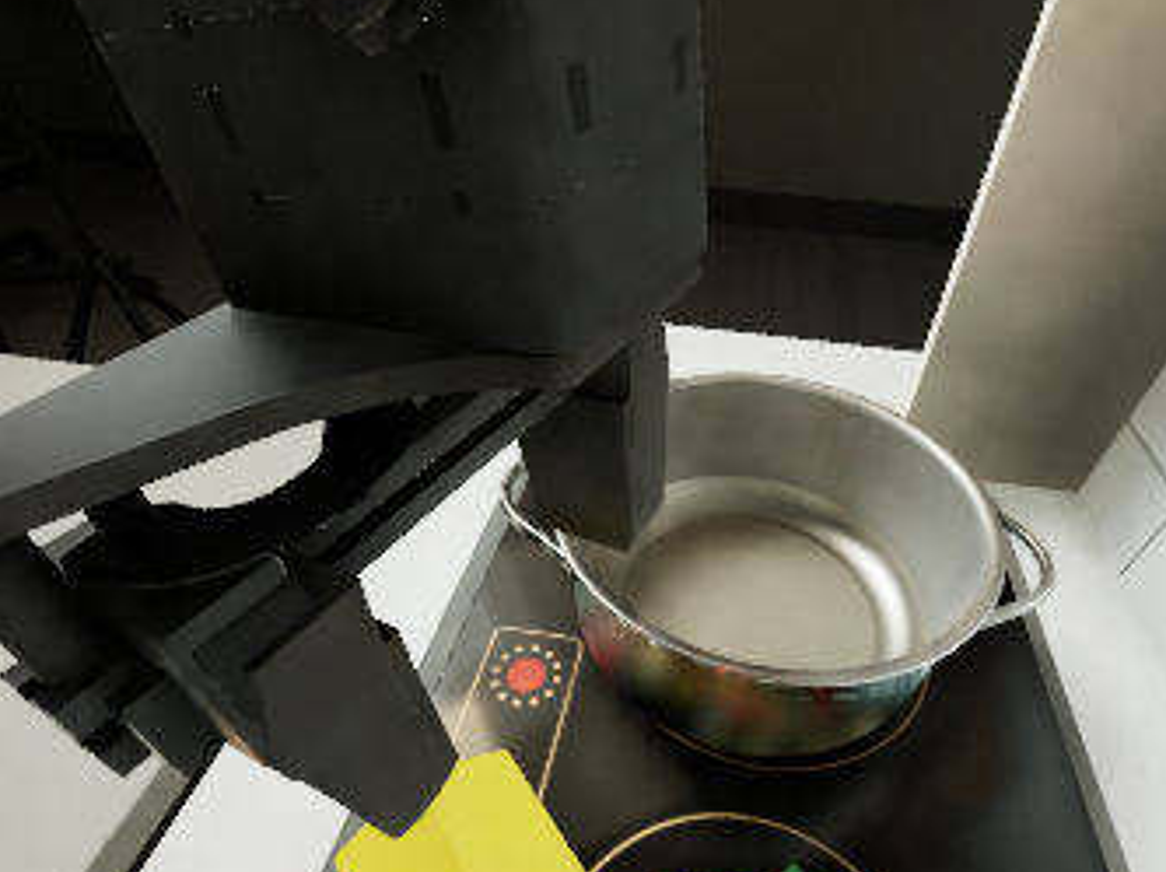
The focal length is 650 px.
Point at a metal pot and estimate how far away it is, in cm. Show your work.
Location: (786, 625)
Edge pixels: (594, 658), (941, 444)
Apparent span = √((941 − 594)² + (658 − 444)²) = 408 px
Real span ≈ 12.2 cm
Depth = focal length × real span / apparent span = 650 × 12.2 / 408 = 19.4 cm
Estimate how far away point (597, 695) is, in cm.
19.0
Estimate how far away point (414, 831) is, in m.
0.127
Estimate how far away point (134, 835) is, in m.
0.288
